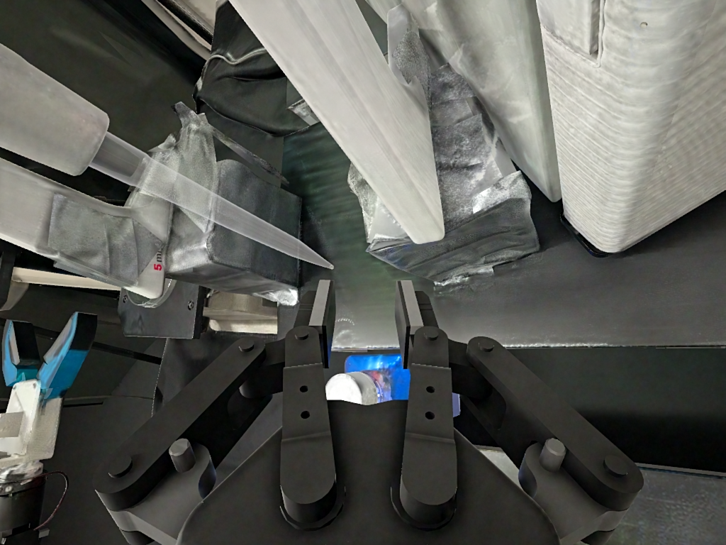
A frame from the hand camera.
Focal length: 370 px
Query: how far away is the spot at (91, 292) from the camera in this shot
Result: 98.7 centimeters
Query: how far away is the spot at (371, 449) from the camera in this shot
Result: 9.4 centimeters
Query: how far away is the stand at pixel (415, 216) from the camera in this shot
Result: 18.0 centimeters
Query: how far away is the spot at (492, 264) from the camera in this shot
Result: 28.5 centimeters
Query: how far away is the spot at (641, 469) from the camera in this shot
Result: 21.8 centimeters
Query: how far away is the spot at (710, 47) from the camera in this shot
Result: 7.6 centimeters
